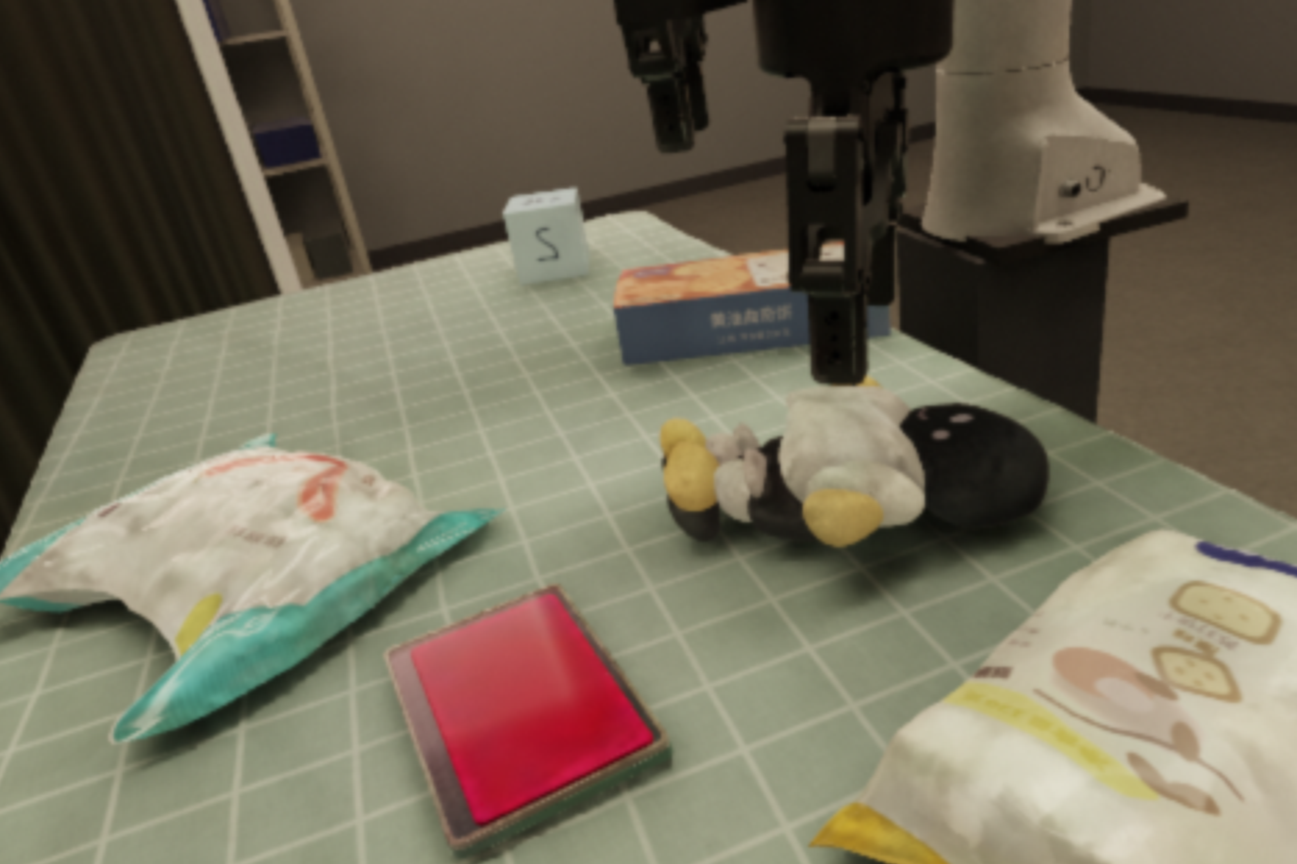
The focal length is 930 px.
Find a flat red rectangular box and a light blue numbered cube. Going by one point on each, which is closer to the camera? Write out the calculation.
Flat red rectangular box: pixel (495, 745), depth ≈ 35.0 cm
Light blue numbered cube: pixel (565, 245), depth ≈ 89.1 cm
Compare the depths: 35.0 < 89.1
Closer to the camera: flat red rectangular box
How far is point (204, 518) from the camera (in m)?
0.462
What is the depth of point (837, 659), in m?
0.388
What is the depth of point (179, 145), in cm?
117.7
